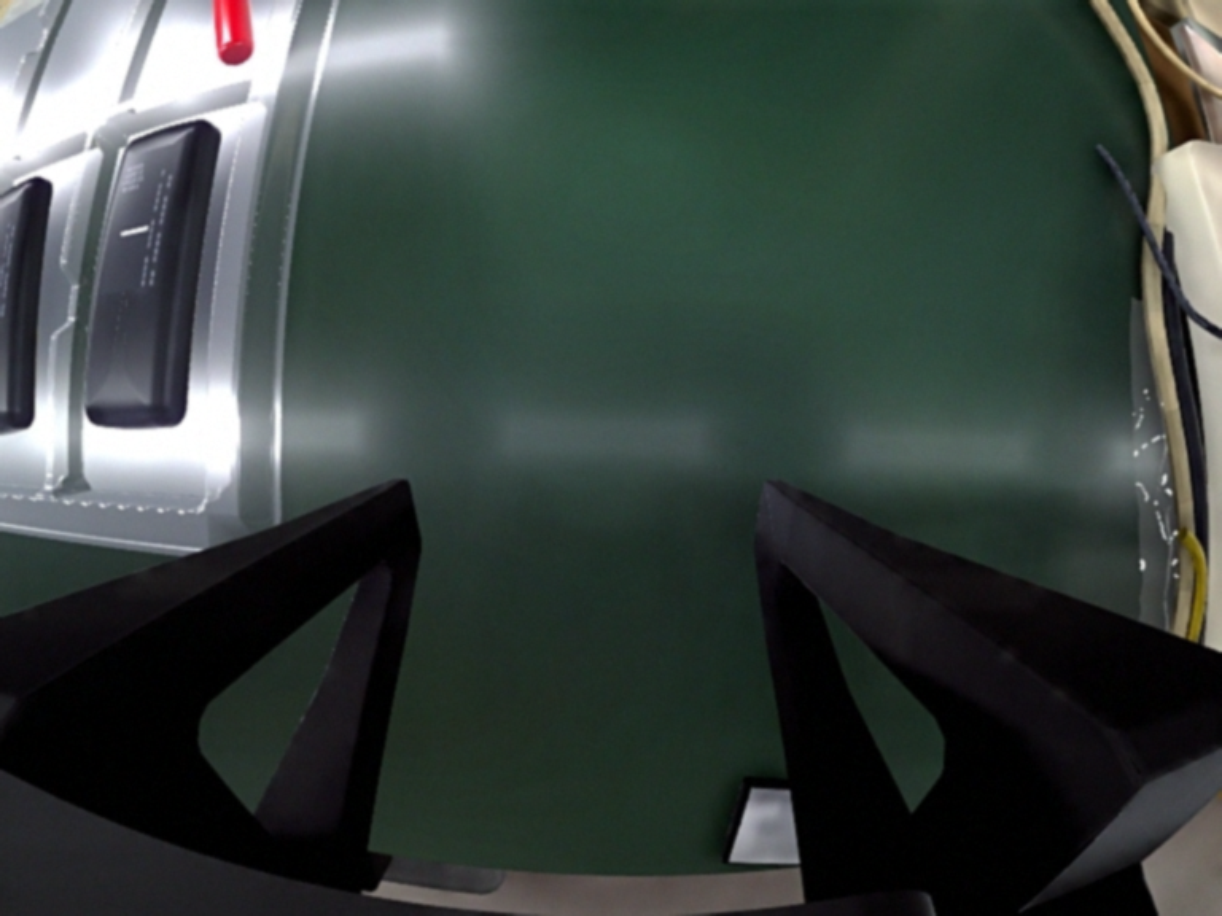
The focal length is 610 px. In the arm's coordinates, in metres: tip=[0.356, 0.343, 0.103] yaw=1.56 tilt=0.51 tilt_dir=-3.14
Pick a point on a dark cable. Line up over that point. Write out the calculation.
Dark cable: pixel (1218, 331)
Where the gripper would land: (597, 484)
Offset right in the picture ≈ 0.214 m
Offset up in the picture ≈ 0.052 m
Picture right, in the arm's axes = (cos(yaw), sin(yaw)) = (cos(1.56), sin(1.56)) = (0.011, 1.000)
Picture up, in the arm's axes = (-sin(yaw), cos(yaw)) = (-1.000, 0.011)
Move = offset right · picture right + offset up · picture up = 0.214 · (0.011, 1.000) + 0.052 · (-1.000, 0.011) = (-0.050, 0.215) m
New position = tip + move = (0.356, 0.343) + (-0.050, 0.215) = (0.306, 0.558) m
Distance to move = √((-0.050)² + 0.215²) = 0.221 m
Already lined up (within 0.02 m)? 0.221 ≥ 0.02, so no
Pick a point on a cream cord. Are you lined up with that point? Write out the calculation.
Cream cord: pixel (1155, 326)
Where the gripper would land: (597, 484)
Offset right in the picture ≈ 0.207 m
Offset up in the picture ≈ 0.057 m
Picture right, in the arm's axes = (cos(yaw), sin(yaw)) = (cos(1.56), sin(1.56)) = (0.011, 1.000)
Picture up, in the arm's axes = (-sin(yaw), cos(yaw)) = (-1.000, 0.011)
Move = offset right · picture right + offset up · picture up = 0.207 · (0.011, 1.000) + 0.057 · (-1.000, 0.011) = (-0.055, 0.208) m
New position = tip + move = (0.356, 0.343) + (-0.055, 0.208) = (0.301, 0.551) m
Distance to move = √((-0.055)² + 0.208²) = 0.215 m
Lined up (within 0.02 m)? 0.215 ≥ 0.02, so no
